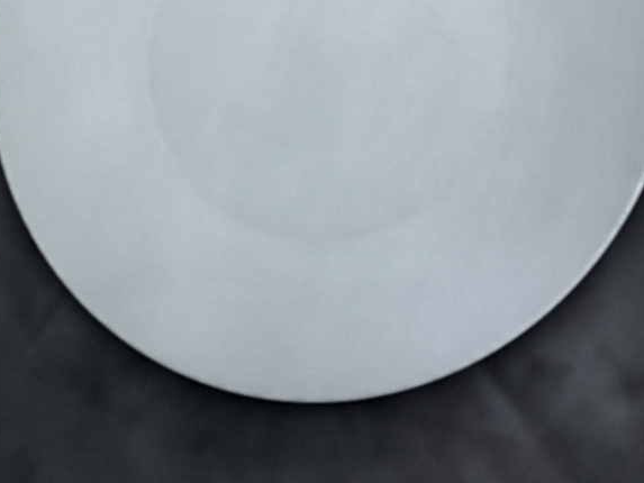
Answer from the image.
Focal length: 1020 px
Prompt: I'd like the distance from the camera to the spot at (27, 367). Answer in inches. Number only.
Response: 11.3

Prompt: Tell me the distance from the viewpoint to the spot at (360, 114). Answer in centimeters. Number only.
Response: 25.9

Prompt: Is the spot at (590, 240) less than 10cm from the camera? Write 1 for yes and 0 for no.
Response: 0

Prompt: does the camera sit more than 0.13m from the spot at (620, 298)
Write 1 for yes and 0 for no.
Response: 1

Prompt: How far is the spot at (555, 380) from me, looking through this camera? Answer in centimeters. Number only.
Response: 24.5

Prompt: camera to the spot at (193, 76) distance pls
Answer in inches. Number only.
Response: 10.7

